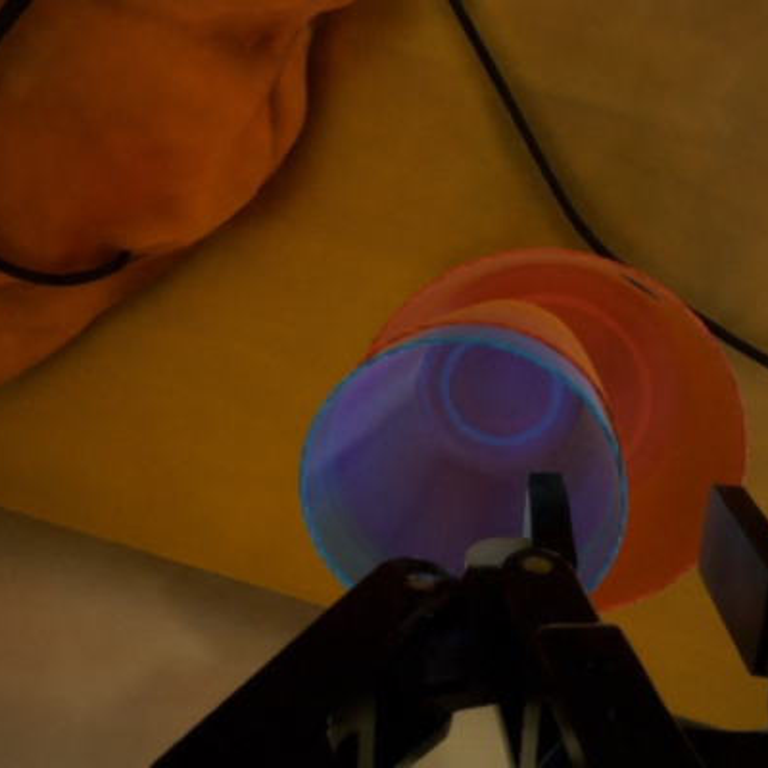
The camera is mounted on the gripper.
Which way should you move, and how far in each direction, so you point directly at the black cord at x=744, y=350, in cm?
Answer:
right: 4.7 / up: 1.8
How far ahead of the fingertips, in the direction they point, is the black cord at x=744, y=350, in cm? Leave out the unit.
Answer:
7.6
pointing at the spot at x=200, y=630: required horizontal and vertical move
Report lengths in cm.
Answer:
left: 15.2 / down: 11.7
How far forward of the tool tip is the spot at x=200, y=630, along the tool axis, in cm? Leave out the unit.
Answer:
12.3
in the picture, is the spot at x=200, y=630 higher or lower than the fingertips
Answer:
lower
